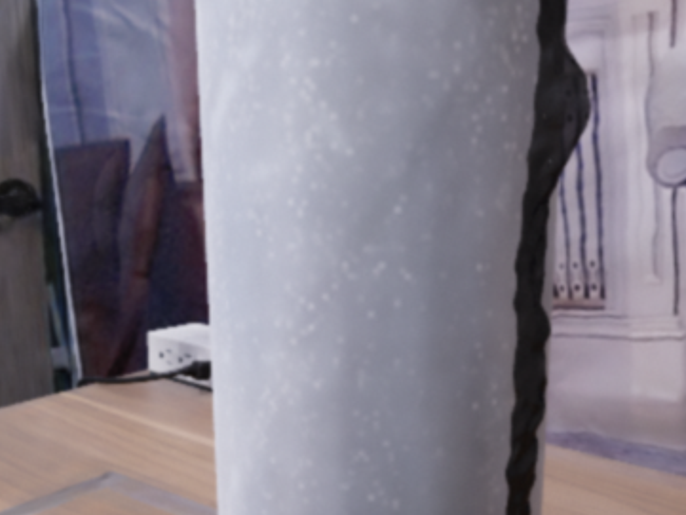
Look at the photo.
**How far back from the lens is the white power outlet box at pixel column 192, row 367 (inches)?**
32.9 in

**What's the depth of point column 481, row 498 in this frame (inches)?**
3.8 in

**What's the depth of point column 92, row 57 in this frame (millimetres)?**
1018 mm

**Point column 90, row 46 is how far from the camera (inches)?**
40.0 in

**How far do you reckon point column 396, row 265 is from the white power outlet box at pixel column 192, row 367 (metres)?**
0.771 m

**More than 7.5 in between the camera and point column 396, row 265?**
nope

